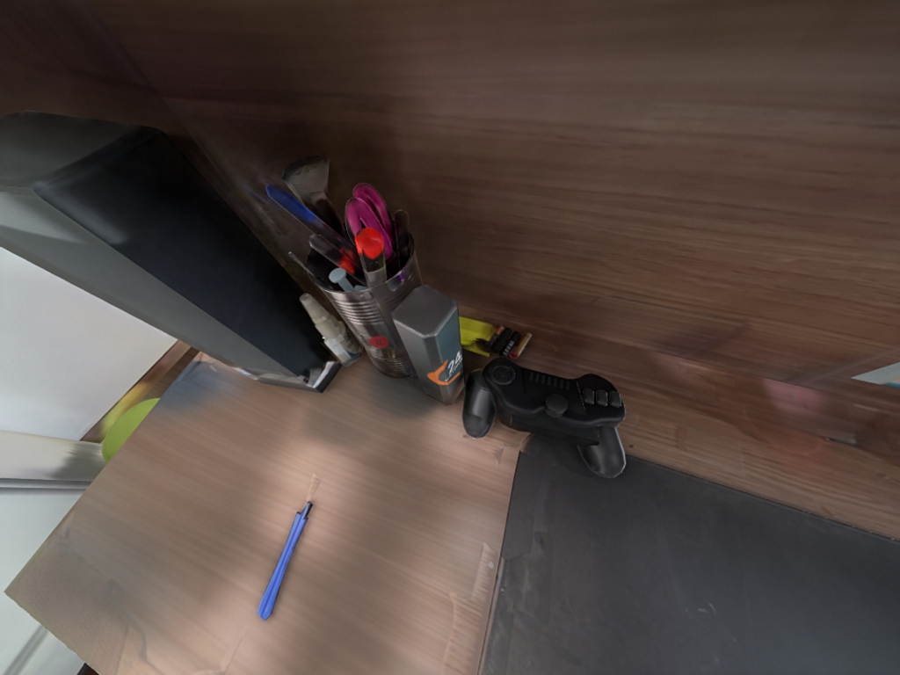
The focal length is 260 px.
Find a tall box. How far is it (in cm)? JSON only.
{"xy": [430, 347], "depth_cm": 18.2}
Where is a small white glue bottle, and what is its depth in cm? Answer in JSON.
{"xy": [344, 341], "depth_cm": 30.1}
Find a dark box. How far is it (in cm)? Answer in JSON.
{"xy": [122, 211], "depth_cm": 13.2}
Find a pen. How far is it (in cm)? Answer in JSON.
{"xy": [327, 246], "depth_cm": 17.7}
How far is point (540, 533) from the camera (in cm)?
23.2
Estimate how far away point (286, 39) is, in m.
0.19
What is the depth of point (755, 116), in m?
0.14
